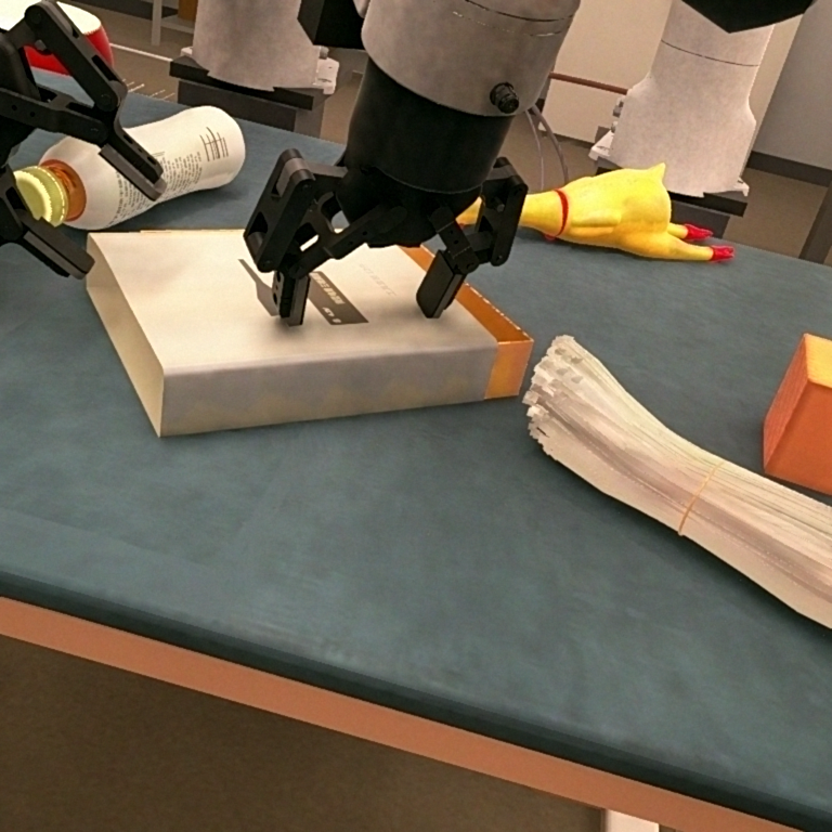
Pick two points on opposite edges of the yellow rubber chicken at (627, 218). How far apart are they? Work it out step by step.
Physical size ≈ 7.2 cm
Opposite edges: (625, 251), (632, 170)
Size in pixels = √((632 - 625)² + (251 - 170)²) = 81 px
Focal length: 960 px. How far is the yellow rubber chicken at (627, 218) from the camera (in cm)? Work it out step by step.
Distance = focal length × physical size / size in pixels = 960 × 7.2 / 81 = 85.3 cm
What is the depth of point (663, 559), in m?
0.49
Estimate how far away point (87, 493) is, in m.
0.44
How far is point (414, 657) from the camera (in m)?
0.40
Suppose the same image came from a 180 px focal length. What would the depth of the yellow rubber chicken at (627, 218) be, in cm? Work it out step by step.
Distance = focal length × physical size / size in pixels = 180 × 7.2 / 81 = 16.0 cm
